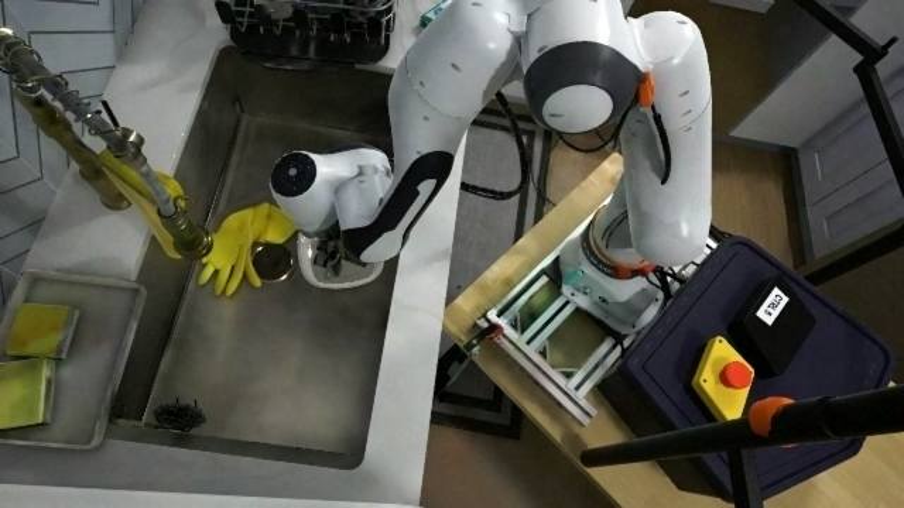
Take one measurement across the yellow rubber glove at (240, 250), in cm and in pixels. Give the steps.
Physical span ≈ 21.7 cm
Edge pixels: (214, 293), (270, 204)
Apparent span = √((270 − 214)² + (293 − 204)²) = 105 px
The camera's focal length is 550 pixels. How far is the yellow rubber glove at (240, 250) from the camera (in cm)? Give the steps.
Depth = focal length × physical span / apparent span = 550 × 21.7 / 105 = 113.7 cm
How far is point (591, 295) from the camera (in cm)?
107.1
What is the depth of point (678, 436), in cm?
66.9
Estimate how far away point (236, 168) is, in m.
1.188
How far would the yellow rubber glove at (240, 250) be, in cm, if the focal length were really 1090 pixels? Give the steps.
Depth = focal length × physical span / apparent span = 1090 × 21.7 / 105 = 225.3 cm
